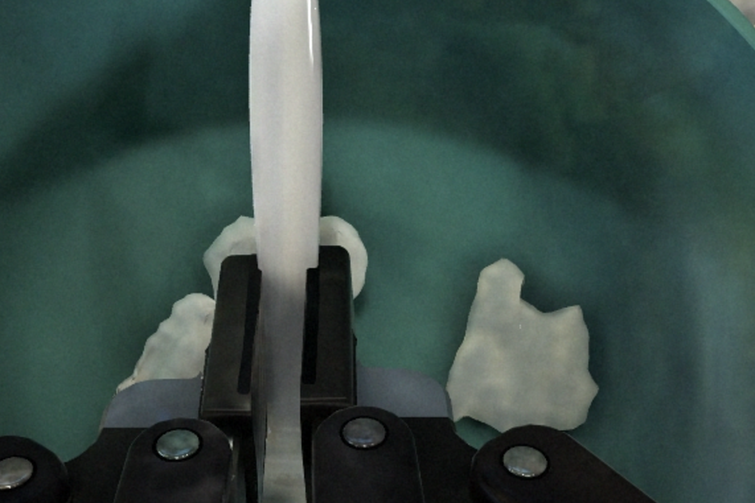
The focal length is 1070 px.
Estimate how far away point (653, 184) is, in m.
0.186
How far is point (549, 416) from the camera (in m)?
0.200
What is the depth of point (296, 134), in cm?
14.9
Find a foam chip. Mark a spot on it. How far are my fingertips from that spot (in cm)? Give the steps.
Where the fingertips would meet: pixel (290, 302), depth ≈ 16.9 cm
Foam chip: pixel (520, 357), depth ≈ 20.1 cm
Ahead = object depth - fingertip depth = 20.1 - 16.9 = 3.2 cm
Right of the fingertips ≈ 4.2 cm
Down from the fingertips ≈ 1.3 cm
Total distance = √(ahead² + right² + down²) = √(3.2² + 4.2² + 1.3²) = 5.4 cm
